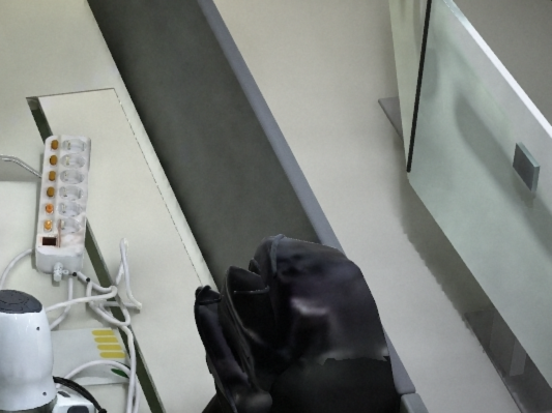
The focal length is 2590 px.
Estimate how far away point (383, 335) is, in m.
3.12
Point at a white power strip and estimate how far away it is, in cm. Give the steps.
Position in the image: (67, 210)
Edges: (39, 206), (86, 209)
Span in pixels = √((86 - 39)² + (209 - 206)²) = 47 px
True span ≈ 7.3 cm
Depth = focal length · true span / span in pixels = 2590 · 7.3 / 47 = 402.3 cm
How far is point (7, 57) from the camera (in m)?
4.37
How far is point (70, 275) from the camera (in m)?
3.90
